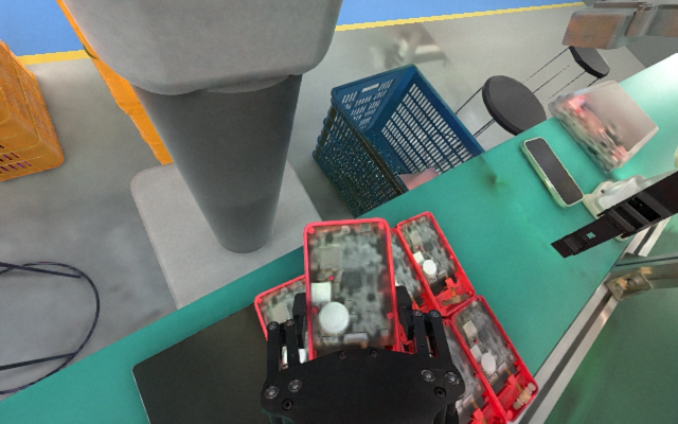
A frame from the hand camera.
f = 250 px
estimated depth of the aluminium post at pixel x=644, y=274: 41.9 cm
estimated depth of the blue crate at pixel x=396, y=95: 121.2 cm
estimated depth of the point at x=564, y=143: 57.1 cm
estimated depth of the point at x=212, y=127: 23.2 cm
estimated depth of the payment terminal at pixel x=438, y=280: 31.6 cm
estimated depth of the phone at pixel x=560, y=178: 49.8 cm
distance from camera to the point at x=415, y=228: 33.3 cm
